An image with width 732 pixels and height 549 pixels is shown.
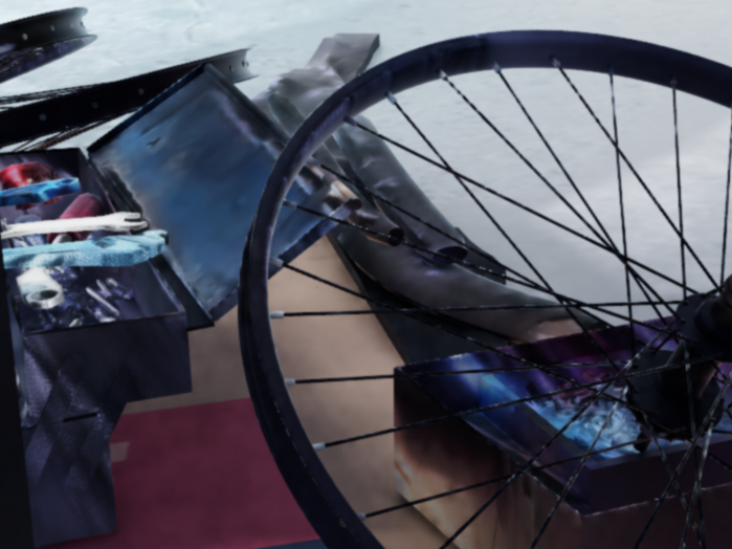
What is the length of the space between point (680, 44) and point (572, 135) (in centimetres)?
37.2

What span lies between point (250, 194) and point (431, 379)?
17.7 cm

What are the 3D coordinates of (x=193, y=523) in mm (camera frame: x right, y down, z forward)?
(-108, 155, 1208)

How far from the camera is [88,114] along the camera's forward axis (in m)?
1.476

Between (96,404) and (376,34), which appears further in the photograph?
(376,34)

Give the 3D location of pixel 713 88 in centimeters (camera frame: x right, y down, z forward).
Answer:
(22.3, -11.9, 123.7)

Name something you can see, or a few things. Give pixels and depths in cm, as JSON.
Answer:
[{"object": "bicycle wheel", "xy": [708, 326], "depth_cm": 103.0}, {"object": "flat white spanner", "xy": [66, 224], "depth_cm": 130.4}, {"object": "light blue wrench", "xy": [142, 251], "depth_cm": 124.3}]

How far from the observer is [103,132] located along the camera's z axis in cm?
200.8

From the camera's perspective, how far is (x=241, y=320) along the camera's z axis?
1.007 metres

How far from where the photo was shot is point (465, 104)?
205.4 centimetres

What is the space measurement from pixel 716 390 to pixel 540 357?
6.73 inches

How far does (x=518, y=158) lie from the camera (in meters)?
1.875

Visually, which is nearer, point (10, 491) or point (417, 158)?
point (10, 491)

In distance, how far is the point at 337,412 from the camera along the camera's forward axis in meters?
1.349

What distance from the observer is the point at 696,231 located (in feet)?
5.484

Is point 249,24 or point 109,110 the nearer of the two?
point 109,110

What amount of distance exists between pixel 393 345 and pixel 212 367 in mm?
137

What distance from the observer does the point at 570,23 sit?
235.6 cm
